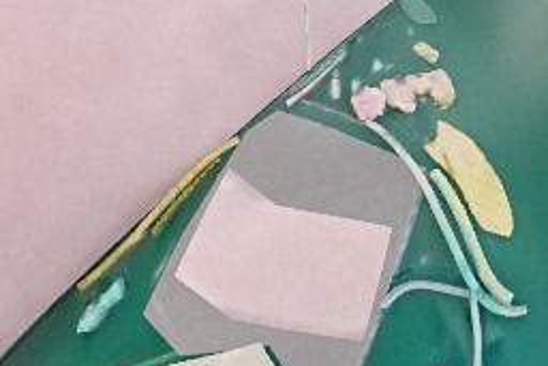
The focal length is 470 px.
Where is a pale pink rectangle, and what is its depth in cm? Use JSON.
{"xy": [302, 219], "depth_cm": 51.0}
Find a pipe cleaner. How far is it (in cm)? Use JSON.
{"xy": [457, 204], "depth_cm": 49.6}
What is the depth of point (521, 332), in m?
0.420
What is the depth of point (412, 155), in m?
0.563
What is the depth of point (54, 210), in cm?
42.6
